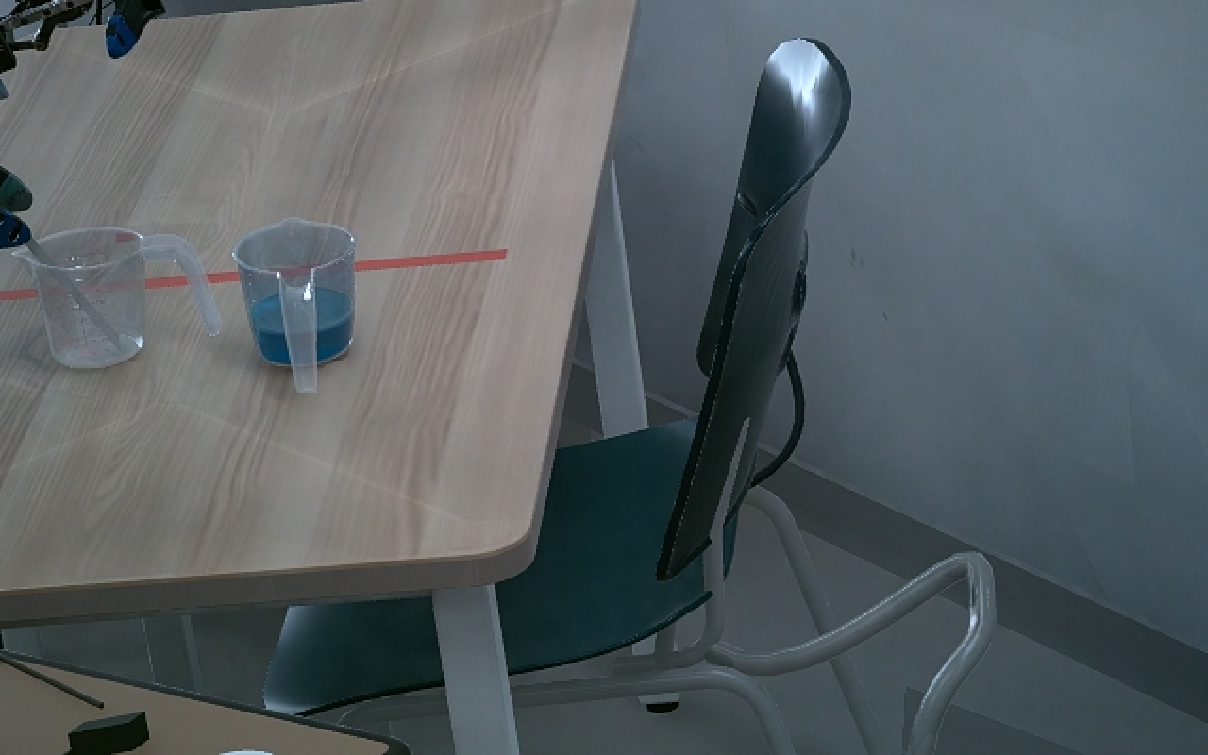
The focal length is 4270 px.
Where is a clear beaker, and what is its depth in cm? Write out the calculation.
Position in the image: (299, 265)
Endpoints: (245, 303), (354, 306)
Span in the image = √((354 - 245)² + (306 - 303)²) = 109 px
Physical span ≈ 8.2 cm
Depth = focal length · physical span / span in the image = 4270 · 8.2 / 109 = 321.2 cm
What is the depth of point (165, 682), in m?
4.24
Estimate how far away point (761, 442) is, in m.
4.58
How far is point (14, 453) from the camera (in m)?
3.16
